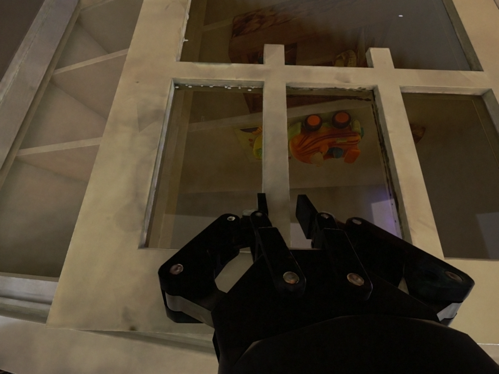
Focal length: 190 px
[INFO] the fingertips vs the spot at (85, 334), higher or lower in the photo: higher
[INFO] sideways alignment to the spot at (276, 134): 0.001m left
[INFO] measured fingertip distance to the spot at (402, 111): 0.172m
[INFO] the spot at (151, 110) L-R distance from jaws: 0.133m left
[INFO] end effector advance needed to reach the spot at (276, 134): 0.045m
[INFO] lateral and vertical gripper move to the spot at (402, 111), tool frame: 0.138m right and 0.079m up
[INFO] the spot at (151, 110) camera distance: 0.204m
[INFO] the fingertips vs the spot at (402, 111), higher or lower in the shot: lower
